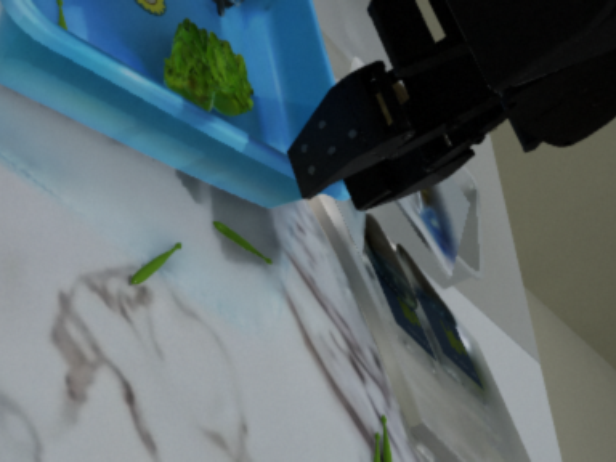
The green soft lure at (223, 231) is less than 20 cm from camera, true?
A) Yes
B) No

B

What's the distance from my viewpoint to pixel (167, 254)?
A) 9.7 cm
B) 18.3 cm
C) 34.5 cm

C

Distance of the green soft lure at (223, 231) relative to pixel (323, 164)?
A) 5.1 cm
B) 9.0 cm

B

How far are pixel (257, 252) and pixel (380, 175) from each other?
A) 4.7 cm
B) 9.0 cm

B

